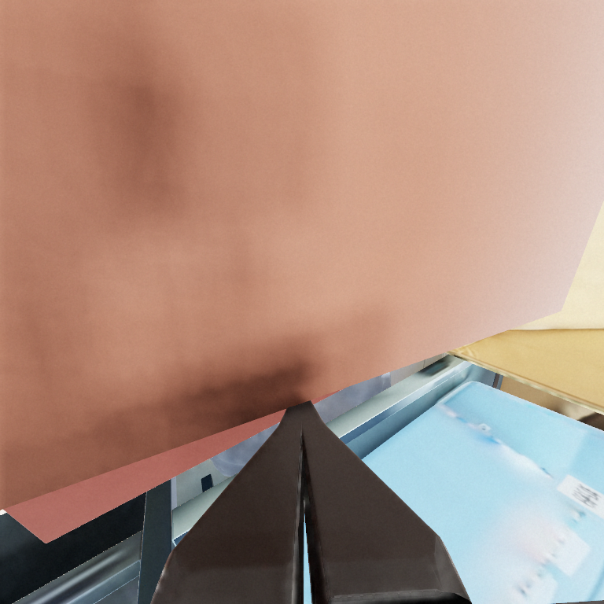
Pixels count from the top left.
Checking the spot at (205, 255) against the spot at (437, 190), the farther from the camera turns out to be the spot at (437, 190).
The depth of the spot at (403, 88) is 2.7 inches.
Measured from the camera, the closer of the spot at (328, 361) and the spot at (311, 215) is the spot at (311, 215).
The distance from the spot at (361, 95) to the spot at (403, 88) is 0.6 inches.
